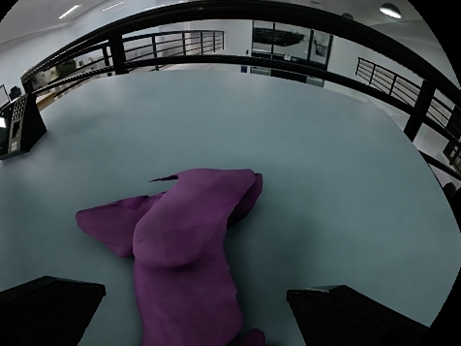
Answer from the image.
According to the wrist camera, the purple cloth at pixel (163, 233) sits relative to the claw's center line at 27 mm up.
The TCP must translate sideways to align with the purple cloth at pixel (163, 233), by 19 mm left.
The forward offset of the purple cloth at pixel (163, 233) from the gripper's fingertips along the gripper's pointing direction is 28 mm.
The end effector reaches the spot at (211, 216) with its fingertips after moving 7 mm right, 36 mm up and 34 mm forward.
